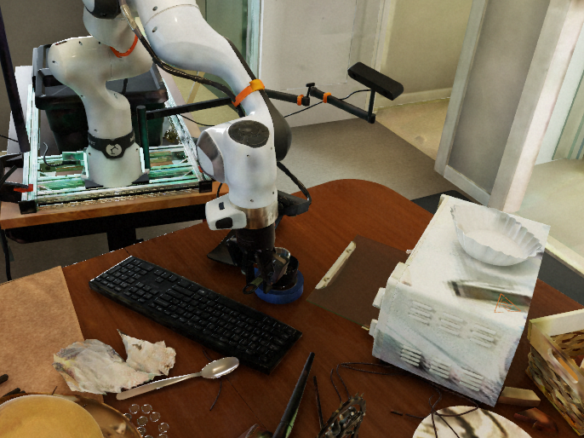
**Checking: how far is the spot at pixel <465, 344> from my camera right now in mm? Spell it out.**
nine hundred fifteen millimetres

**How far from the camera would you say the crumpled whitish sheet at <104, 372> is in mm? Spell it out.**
nine hundred fifty-two millimetres

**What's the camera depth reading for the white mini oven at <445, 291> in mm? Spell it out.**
nine hundred twenty-six millimetres

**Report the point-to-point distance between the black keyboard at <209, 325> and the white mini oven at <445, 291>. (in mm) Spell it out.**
four hundred fifty millimetres

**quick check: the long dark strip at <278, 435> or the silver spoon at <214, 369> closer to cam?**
the long dark strip

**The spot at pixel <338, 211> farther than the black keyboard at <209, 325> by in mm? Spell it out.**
four hundred sixteen millimetres

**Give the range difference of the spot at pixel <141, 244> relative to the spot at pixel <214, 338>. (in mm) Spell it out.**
two hundred sixty-six millimetres

